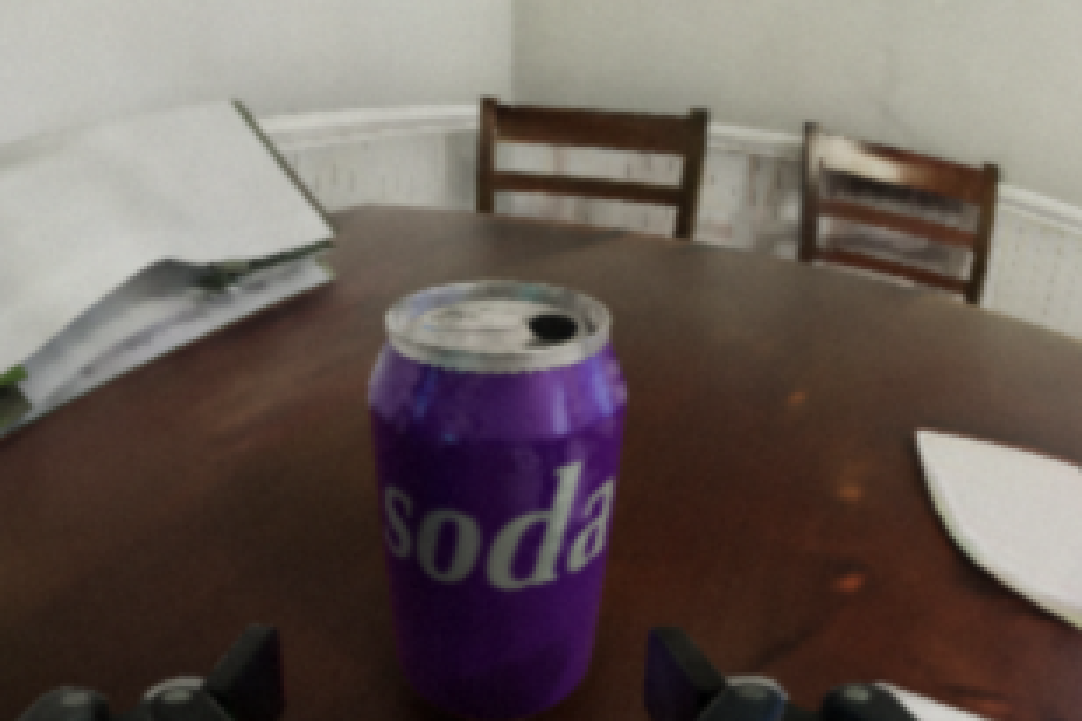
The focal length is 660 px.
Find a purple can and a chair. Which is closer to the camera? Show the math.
Purple can: at (460, 428), depth ≈ 13.8 cm
Chair: at (891, 162), depth ≈ 102.5 cm
Depths: 13.8 < 102.5
Answer: purple can
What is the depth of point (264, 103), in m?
0.888
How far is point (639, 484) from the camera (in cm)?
32.0
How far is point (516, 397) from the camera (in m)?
0.137
